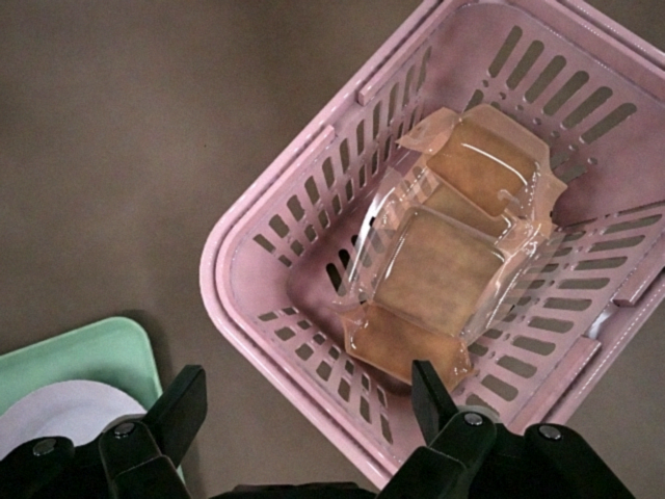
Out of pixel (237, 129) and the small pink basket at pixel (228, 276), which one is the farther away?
pixel (237, 129)
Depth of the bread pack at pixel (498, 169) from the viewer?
9.7 in
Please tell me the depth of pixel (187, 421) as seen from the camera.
5.0 in
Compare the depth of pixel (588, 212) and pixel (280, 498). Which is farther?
pixel (588, 212)
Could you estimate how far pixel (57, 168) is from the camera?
14.9 in
